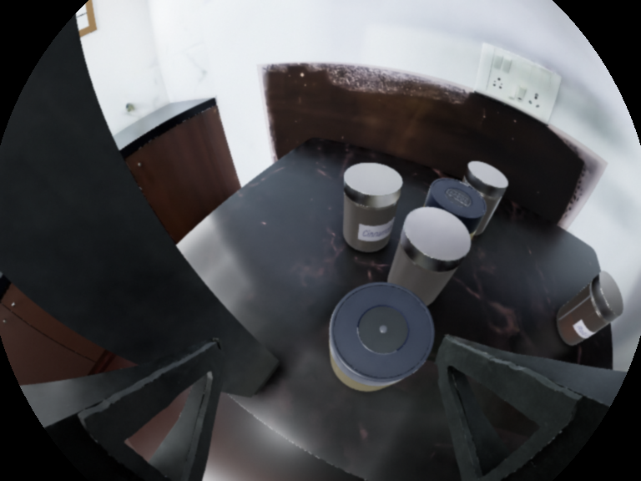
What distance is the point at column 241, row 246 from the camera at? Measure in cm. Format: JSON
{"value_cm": 37.4}
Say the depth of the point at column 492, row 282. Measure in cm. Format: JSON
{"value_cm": 29.5}
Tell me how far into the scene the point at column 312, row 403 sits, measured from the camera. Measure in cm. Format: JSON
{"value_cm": 21.5}
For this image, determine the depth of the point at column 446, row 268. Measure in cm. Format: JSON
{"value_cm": 20.7}
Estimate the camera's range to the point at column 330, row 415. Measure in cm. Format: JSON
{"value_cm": 20.4}
